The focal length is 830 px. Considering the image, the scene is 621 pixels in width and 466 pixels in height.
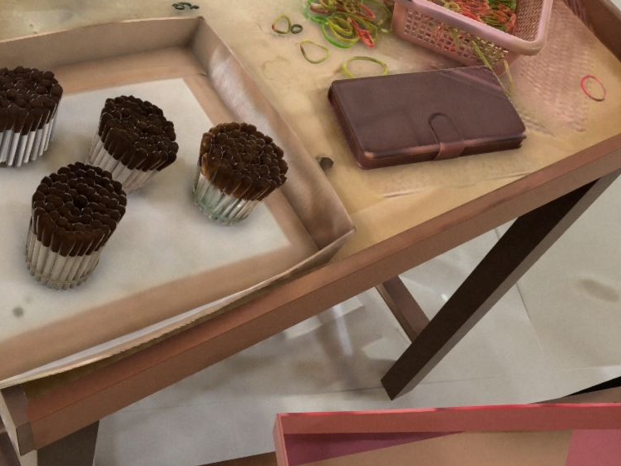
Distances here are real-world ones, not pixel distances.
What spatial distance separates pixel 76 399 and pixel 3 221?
5.54 inches

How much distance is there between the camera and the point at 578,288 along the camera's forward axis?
67.06 inches

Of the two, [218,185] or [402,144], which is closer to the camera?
[218,185]

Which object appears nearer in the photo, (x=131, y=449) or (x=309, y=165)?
(x=309, y=165)

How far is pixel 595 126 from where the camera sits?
0.84 metres

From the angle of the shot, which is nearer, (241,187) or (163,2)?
(241,187)

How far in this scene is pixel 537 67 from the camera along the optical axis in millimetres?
865

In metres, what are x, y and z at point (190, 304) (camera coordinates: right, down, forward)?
(-0.086, 0.051, 0.593)

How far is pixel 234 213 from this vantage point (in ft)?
2.08

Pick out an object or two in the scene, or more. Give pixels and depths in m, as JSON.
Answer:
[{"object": "brown case", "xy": [416, 114], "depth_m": 0.754}, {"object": "loose colourful rubber bands", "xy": [364, 19], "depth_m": 0.831}]

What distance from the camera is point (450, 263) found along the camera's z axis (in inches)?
65.01

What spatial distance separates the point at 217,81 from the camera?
2.388ft

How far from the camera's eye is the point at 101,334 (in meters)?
0.55

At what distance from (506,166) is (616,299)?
3.457 ft

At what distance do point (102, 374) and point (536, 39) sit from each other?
0.52 metres

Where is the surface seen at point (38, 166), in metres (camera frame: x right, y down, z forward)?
(-0.201, -0.050, 0.608)

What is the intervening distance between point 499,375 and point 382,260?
3.212 feet

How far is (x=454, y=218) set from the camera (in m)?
0.68
